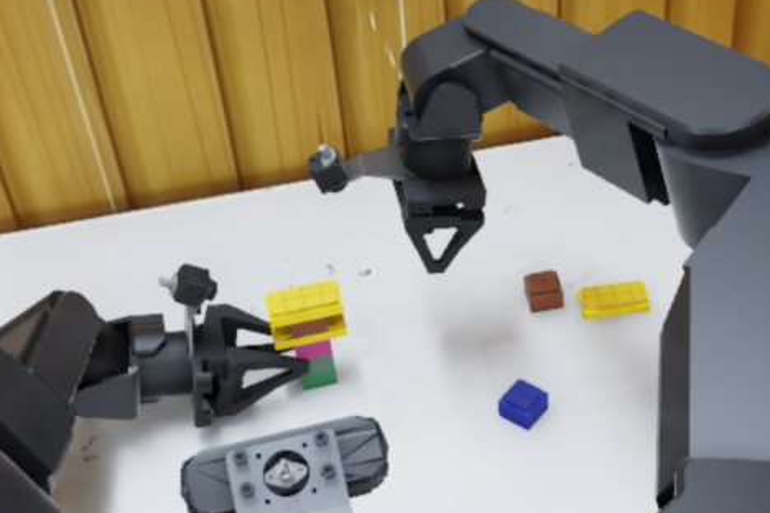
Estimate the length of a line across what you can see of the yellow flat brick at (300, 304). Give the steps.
Actual size ~ 6.3 cm
Edge pixels: (268, 311), (340, 296)
Size in the image = sqrt((340 - 268)**2 + (311 - 296)**2) = 74 px
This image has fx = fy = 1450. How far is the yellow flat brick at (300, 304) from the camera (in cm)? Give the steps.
Distance = focal length * actual size / size in the image = 1450 * 6.3 / 74 = 123.4 cm
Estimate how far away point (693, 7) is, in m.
1.505
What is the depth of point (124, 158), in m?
1.459
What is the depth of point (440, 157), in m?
1.166
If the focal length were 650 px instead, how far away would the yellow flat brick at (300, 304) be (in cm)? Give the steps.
Distance = focal length * actual size / size in the image = 650 * 6.3 / 74 = 55.3 cm
